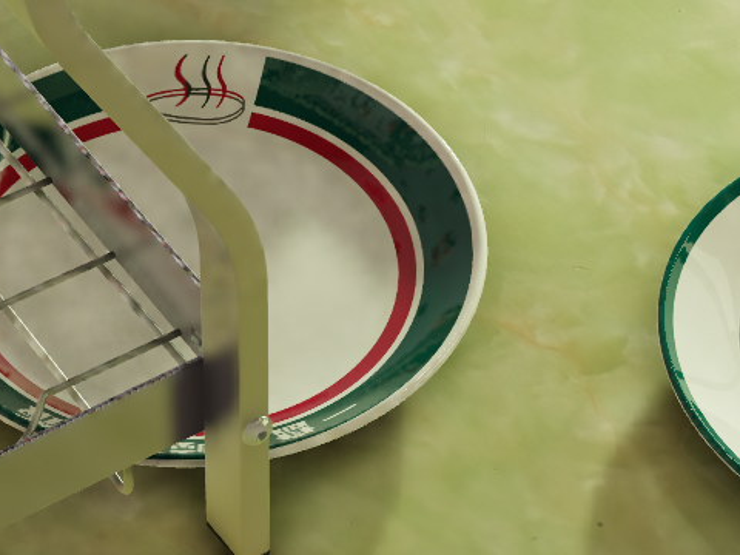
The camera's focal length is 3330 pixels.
In this image, the depth of pixel 222,17 is roughly 1.115 meters.
In this image, the depth of pixel 262,322 is roughly 0.882 meters.
In this image, the depth of pixel 341,191 is roughly 1.048 meters.
In this image, the depth of the silver dish rack near 215,309 is roughly 0.887 meters.
In this image, the depth of pixel 319,400 is roughly 0.983 meters.
In this image, the depth of pixel 93,438 is roughly 0.902 meters.
The 3D distance between pixel 341,191 and the silver dish rack near 215,309 comes to 0.168 meters.
Along the camera's viewing axis, pixel 94,302 is 1.012 meters out.
